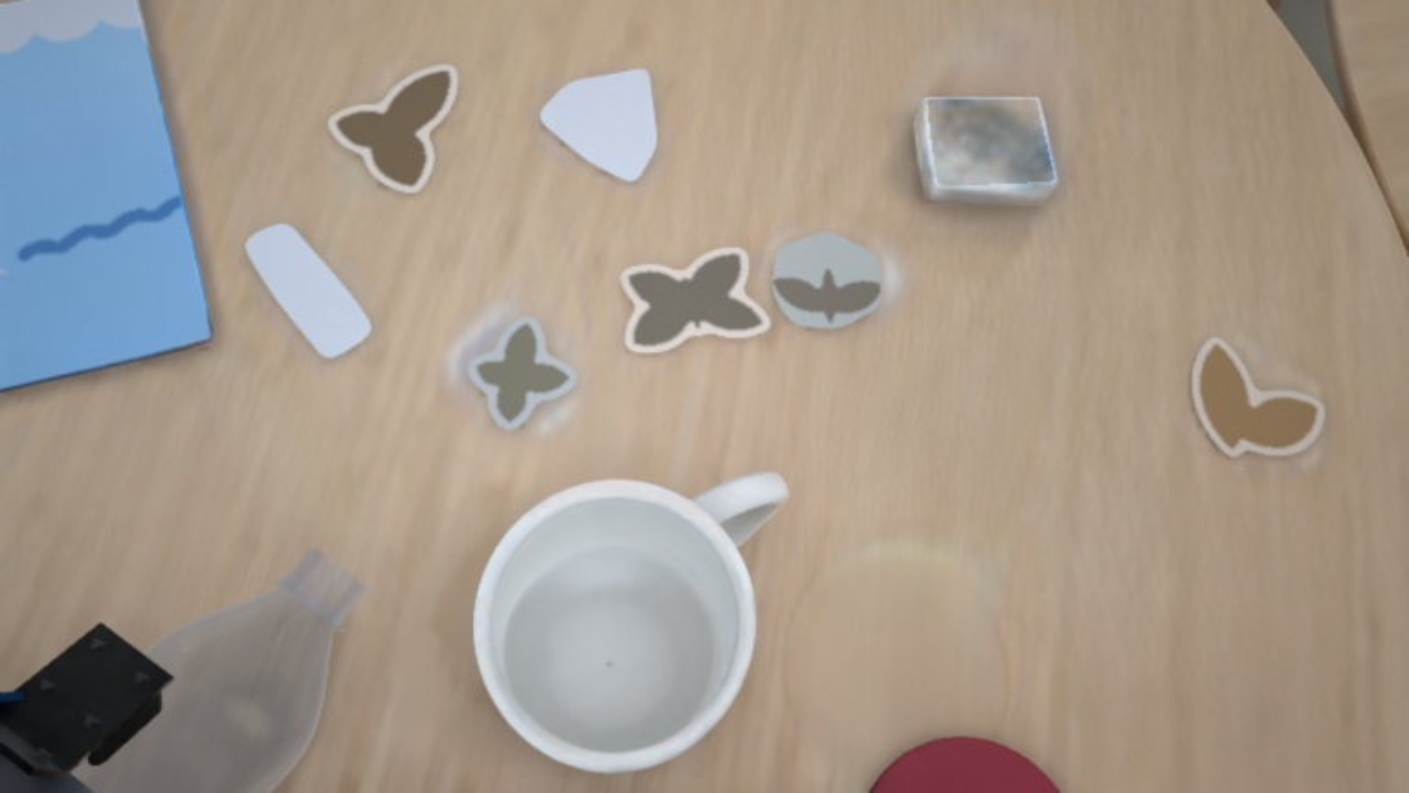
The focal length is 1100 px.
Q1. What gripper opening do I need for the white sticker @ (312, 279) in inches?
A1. about 1.1 in

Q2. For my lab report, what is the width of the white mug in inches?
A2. about 3.6 in

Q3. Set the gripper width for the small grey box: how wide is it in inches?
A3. about 2.6 in

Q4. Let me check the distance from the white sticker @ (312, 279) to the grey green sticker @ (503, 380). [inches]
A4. about 4.0 in

